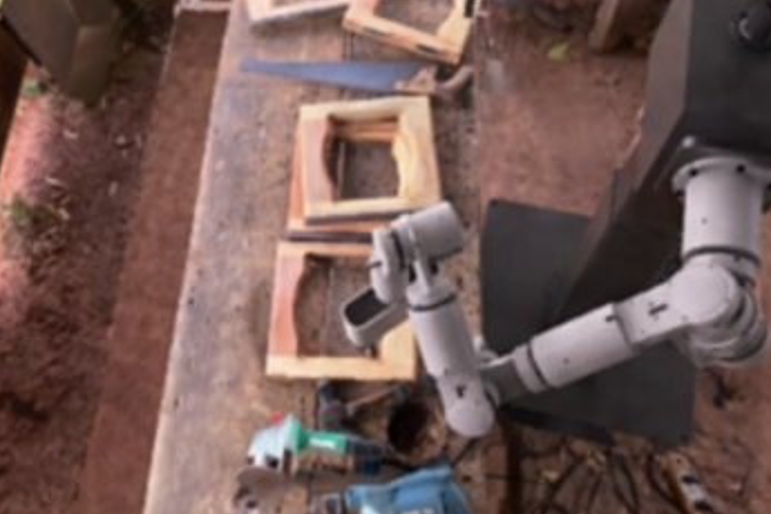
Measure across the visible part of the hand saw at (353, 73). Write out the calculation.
Actual size ≈ 54.0 cm
Edge pixels: (241, 61), (466, 87)
Apparent size = sqrt((466 - 241)^2 + (87 - 61)^2) = 226 px
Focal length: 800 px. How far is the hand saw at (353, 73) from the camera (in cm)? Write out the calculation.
Depth = focal length * actual size / apparent size = 800 * 54.0 / 226 = 191.2 cm
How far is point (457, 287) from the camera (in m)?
1.621
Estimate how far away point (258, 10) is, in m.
1.961
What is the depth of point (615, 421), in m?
1.928
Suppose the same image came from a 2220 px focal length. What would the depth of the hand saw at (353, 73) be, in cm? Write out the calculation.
Depth = focal length * actual size / apparent size = 2220 * 54.0 / 226 = 530.4 cm
